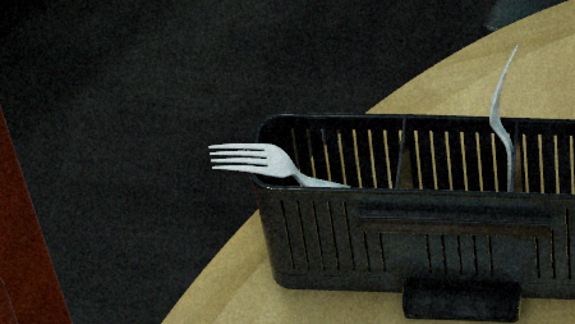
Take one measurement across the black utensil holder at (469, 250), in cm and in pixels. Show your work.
Physical span: about 13.8 cm
Edges: (453, 319), (460, 115)
Apparent span = sqrt((460 - 453)^2 + (319 - 115)^2) = 204 px
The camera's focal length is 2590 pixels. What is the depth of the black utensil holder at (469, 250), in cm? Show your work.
Depth = focal length * physical span / apparent span = 2590 * 13.8 / 204 = 175.2 cm
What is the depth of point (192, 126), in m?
2.532
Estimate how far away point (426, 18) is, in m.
2.584
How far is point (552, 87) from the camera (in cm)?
180.1
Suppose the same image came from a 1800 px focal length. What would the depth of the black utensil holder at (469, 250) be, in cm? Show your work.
Depth = focal length * physical span / apparent span = 1800 * 13.8 / 204 = 121.8 cm
